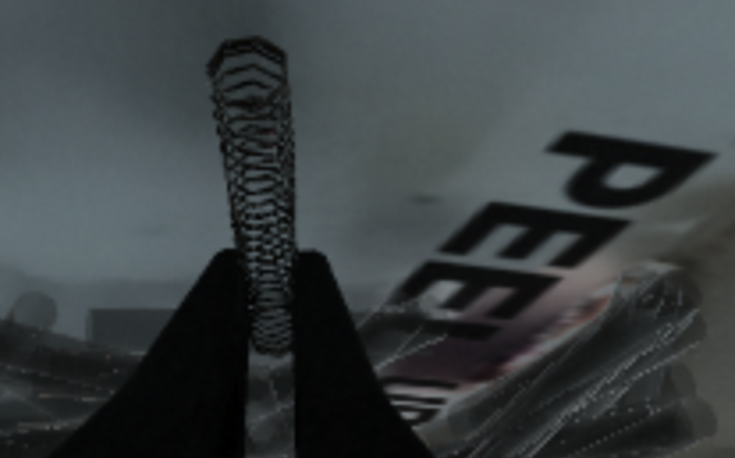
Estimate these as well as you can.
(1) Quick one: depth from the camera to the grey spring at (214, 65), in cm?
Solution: Roughly 9.3 cm.
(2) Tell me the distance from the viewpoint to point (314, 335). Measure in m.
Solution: I'd estimate 0.107 m.
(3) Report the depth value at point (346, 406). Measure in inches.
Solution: Somewhere near 3.7 in.
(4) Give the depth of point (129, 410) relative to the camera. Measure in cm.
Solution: It's roughly 9.4 cm from the lens.
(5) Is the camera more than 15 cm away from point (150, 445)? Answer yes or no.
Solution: no
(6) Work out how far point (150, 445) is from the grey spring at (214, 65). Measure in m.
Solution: It's about 0.032 m.
